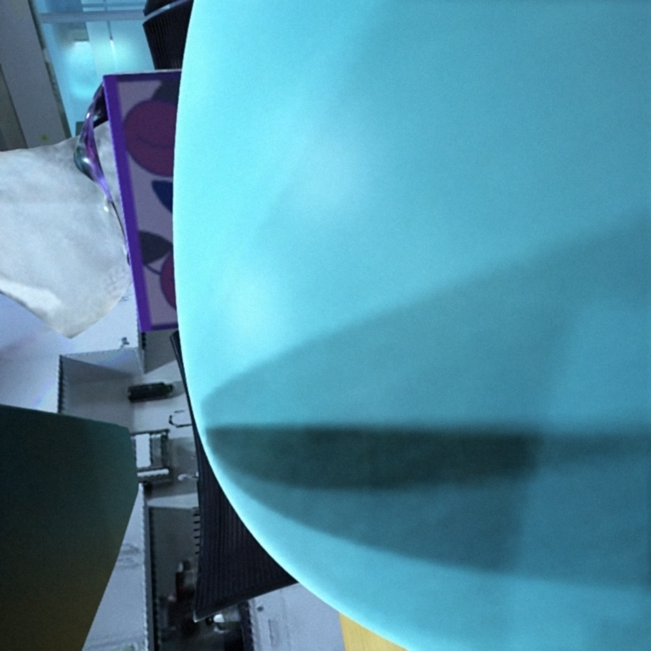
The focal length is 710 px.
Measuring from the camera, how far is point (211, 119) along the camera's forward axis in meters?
0.08

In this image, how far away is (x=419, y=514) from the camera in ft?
0.25

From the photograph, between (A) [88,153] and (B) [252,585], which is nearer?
(A) [88,153]

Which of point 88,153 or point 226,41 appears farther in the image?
point 88,153

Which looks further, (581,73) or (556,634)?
(556,634)

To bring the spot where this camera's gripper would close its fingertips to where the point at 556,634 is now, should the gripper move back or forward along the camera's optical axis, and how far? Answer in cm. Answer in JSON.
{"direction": "back", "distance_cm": 2.2}

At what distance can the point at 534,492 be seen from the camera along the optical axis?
69mm

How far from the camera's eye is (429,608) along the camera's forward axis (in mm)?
87

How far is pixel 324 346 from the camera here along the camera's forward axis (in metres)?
0.07

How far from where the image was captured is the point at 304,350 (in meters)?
0.08

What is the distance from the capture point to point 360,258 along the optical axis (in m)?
0.07

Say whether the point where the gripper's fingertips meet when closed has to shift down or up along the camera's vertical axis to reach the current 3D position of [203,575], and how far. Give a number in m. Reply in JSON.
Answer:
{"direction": "down", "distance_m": 0.302}

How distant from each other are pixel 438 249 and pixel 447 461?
0.071ft

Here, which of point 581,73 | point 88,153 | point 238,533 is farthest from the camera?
point 238,533

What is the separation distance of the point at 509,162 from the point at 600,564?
0.04 m

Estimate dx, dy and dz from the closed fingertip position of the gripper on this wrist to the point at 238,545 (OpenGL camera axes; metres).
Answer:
(-0.119, -0.264, -0.808)

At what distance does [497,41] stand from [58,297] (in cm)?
32.2

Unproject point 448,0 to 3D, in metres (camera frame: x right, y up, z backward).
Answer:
(0.011, 0.030, -0.065)

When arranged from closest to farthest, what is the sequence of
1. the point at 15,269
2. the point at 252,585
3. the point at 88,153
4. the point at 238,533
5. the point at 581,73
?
the point at 581,73 → the point at 88,153 → the point at 15,269 → the point at 252,585 → the point at 238,533

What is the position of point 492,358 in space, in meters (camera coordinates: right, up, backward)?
(0.015, -0.003, -0.066)

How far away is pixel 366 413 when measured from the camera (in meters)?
0.07

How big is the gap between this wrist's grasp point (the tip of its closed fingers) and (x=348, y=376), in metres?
0.03

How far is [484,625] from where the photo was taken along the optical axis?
84 mm

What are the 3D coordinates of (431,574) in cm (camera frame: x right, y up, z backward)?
(1.2, -2.9, -8.2)

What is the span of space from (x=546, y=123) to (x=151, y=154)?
265mm

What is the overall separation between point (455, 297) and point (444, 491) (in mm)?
21

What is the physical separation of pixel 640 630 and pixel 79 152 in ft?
0.97
